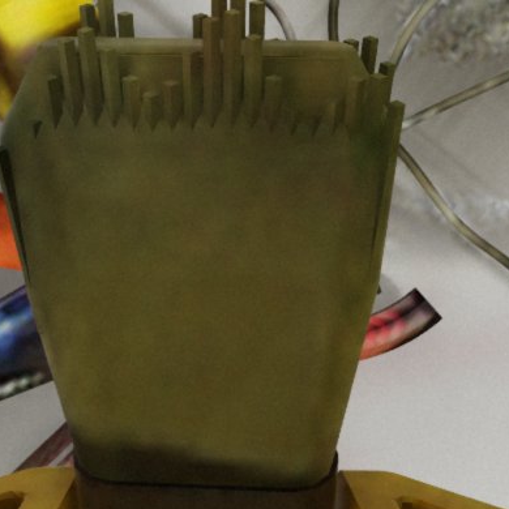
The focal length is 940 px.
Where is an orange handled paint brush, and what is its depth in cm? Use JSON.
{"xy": [167, 286], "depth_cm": 7.3}
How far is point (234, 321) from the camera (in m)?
0.07
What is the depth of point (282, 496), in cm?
8.5
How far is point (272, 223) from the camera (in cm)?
7.0
